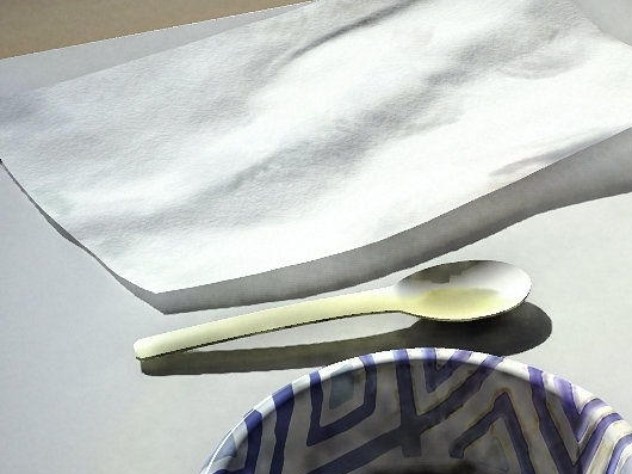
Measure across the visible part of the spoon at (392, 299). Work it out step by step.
True size ≈ 12.3 cm
Edge pixels: (208, 322), (530, 282)
Size in the image = √((530 − 208)² + (322 − 282)²) = 324 px
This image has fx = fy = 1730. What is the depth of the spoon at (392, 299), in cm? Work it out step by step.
Distance = focal length × true size / size in the image = 1730 × 12.3 / 324 = 65.7 cm
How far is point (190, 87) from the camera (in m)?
0.77
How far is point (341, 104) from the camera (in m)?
0.76
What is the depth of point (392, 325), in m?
0.66
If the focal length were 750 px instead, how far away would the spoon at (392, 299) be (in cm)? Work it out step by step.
Distance = focal length × true size / size in the image = 750 × 12.3 / 324 = 28.5 cm
